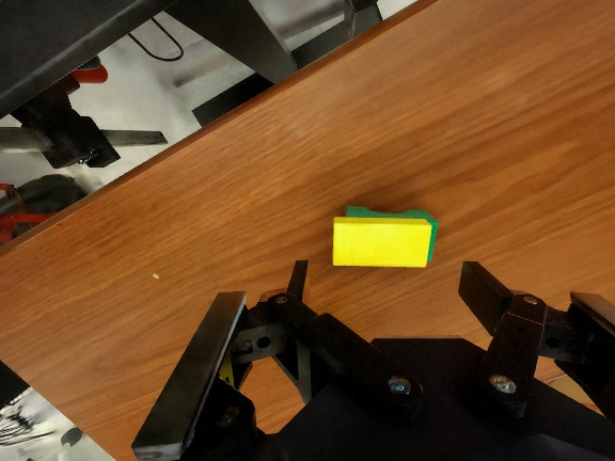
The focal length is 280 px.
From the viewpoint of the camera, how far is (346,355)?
0.078 m

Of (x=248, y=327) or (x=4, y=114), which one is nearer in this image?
(x=248, y=327)

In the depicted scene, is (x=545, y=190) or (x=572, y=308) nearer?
(x=572, y=308)

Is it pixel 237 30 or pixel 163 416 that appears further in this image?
pixel 237 30

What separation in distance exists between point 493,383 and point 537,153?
0.193 m

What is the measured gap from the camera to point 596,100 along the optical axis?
17.1cm

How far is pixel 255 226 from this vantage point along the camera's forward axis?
0.227 m

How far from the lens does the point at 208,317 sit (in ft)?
0.325

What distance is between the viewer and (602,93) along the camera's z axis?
0.557 ft

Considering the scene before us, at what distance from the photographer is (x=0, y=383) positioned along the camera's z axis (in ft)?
3.188

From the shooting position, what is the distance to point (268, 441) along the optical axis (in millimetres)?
71

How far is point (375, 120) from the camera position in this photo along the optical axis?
0.628 feet

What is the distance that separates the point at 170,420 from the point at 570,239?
278mm

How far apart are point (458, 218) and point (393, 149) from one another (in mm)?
74

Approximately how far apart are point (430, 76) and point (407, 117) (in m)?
0.029

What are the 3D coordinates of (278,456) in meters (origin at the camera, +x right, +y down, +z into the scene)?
(-0.006, 0.053, 0.068)

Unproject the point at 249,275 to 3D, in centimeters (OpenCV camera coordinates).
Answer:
(-4.6, 3.7, 24.2)
